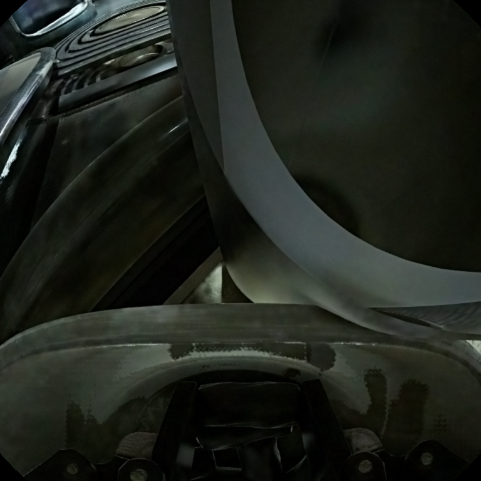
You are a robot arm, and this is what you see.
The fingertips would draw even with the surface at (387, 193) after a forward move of 0.5 in.
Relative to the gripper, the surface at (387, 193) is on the right.
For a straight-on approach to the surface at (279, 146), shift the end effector 0.5 in to the right and 3.9 in up.
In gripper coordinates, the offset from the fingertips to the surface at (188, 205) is 0.9 in to the left, 2.9 in up and 0.8 in forward.
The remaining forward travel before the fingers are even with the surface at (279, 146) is 0.9 in.
